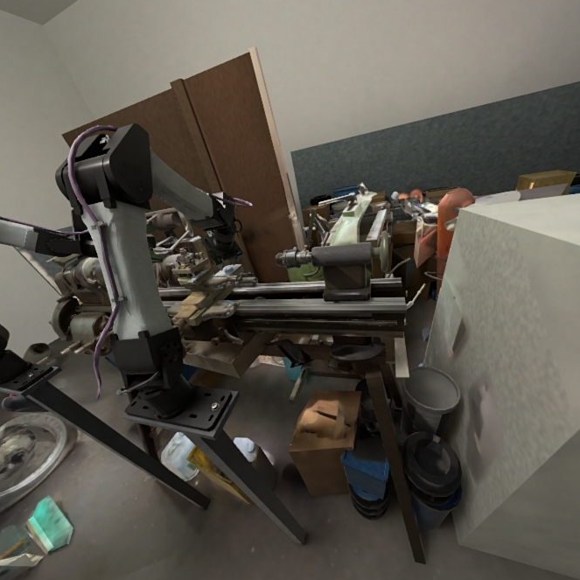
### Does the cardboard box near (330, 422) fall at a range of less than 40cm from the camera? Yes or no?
No.

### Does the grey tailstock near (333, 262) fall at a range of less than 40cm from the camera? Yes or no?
No.

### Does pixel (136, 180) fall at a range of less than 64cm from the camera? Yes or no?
Yes.

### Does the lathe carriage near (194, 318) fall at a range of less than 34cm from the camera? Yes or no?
No.

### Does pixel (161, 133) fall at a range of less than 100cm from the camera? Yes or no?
No.

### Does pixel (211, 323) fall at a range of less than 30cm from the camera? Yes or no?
No.

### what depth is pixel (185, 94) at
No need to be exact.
153cm from the camera.

